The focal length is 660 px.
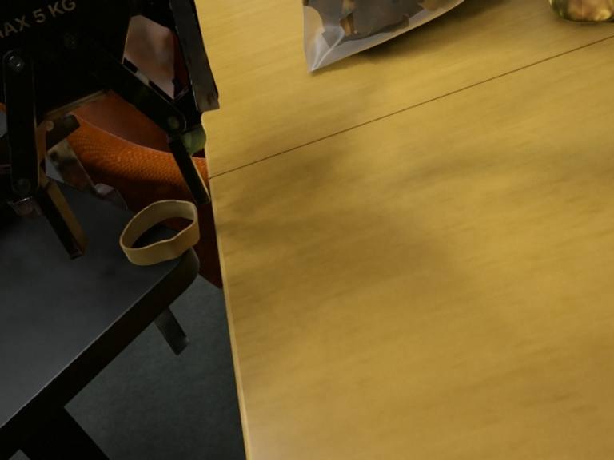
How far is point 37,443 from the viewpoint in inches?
23.65

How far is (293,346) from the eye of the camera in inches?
10.80

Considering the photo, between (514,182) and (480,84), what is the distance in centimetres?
9.7

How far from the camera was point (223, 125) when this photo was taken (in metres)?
0.437

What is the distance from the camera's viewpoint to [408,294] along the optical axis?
0.914ft

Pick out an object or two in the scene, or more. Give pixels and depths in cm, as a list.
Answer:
- brown ring (169, 250): 33.5 cm

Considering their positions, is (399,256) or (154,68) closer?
(399,256)

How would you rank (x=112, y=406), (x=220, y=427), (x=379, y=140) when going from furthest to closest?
(x=112, y=406) > (x=220, y=427) > (x=379, y=140)

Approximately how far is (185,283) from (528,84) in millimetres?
222

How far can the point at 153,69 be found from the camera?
0.880m

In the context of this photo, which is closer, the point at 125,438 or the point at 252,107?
the point at 252,107

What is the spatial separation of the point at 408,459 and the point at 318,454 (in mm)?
32

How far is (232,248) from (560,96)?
0.640ft

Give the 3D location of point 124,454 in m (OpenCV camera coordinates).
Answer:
(-0.332, 0.408, 1.193)

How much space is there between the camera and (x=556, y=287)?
0.260 meters

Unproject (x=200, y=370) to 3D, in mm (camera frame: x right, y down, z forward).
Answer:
(-211, 277, 1295)

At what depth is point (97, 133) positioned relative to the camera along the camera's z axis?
0.639 meters

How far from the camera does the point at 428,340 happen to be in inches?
10.13
